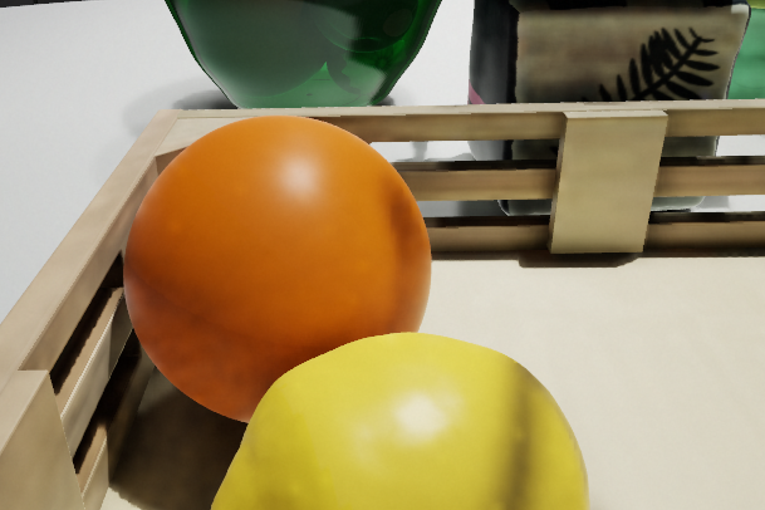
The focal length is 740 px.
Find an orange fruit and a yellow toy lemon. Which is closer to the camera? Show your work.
Orange fruit: pixel (248, 299), depth ~ 13.6 cm
Yellow toy lemon: pixel (442, 474), depth ~ 10.1 cm
Compare the depths: 10.1 < 13.6
Closer to the camera: yellow toy lemon
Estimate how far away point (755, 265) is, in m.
0.24
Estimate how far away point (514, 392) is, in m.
0.11
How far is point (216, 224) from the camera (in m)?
0.14
